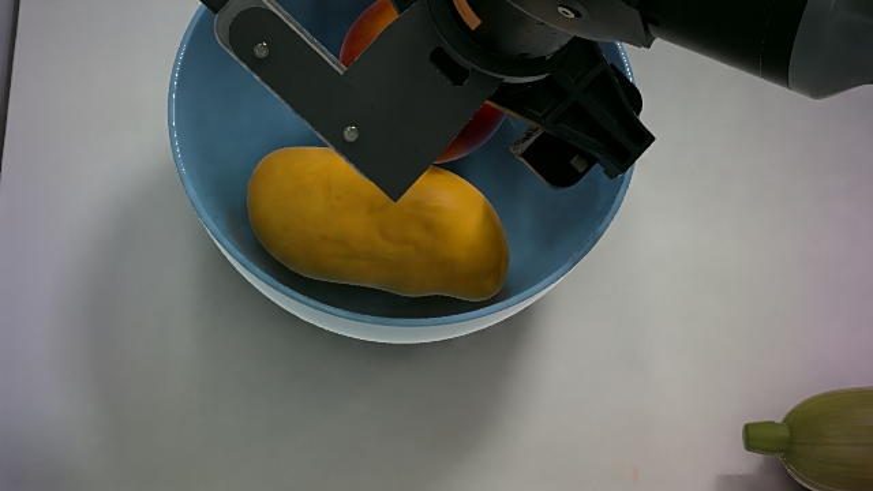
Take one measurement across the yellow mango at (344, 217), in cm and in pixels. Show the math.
True size: about 11.6 cm
Edges: (247, 201), (508, 246)
Size in pixels = sqrt((508 - 247)^2 + (246 - 201)^2) = 265 px
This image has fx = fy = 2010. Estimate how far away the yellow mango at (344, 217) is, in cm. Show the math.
Depth = focal length * true size / size in pixels = 2010 * 11.6 / 265 = 88.0 cm
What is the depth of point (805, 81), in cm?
61.2
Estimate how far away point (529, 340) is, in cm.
91.7
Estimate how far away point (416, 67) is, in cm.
74.3
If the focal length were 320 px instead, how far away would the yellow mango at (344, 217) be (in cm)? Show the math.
Depth = focal length * true size / size in pixels = 320 * 11.6 / 265 = 14.0 cm
